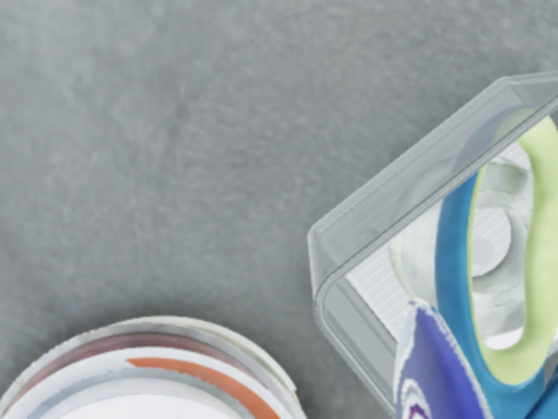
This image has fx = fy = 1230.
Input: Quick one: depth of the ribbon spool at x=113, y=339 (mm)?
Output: The depth is 355 mm.
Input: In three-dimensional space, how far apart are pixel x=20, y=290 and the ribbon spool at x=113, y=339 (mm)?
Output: roughly 37 mm
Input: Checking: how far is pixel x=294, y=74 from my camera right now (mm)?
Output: Somewhere near 373 mm.
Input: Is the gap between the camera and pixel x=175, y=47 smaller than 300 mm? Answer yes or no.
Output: No
